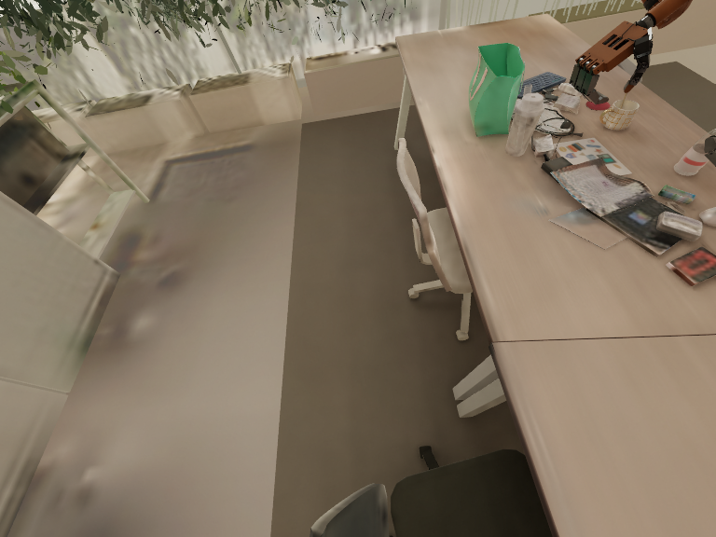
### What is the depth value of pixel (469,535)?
30.2in.

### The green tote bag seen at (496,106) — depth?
44.3in from the camera.

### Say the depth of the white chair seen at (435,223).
It's about 54.5in away.

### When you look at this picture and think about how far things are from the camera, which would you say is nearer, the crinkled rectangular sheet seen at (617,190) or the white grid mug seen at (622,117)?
The crinkled rectangular sheet is in front.

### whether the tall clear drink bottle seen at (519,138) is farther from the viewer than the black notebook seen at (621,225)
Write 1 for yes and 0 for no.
1

